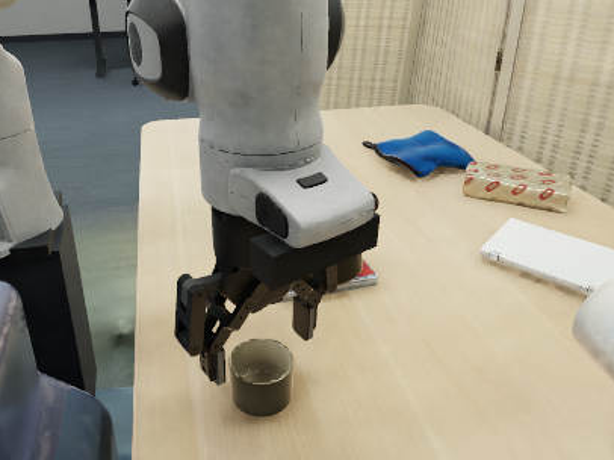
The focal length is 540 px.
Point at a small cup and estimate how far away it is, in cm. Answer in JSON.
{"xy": [251, 369], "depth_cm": 50.3}
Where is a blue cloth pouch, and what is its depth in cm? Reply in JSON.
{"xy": [412, 149], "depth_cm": 96.3}
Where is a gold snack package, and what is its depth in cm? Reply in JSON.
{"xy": [492, 183], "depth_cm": 82.3}
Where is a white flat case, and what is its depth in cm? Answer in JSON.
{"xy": [558, 259], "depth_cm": 64.7}
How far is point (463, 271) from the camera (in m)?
0.658
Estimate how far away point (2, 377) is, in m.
0.511
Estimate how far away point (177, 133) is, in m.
1.130
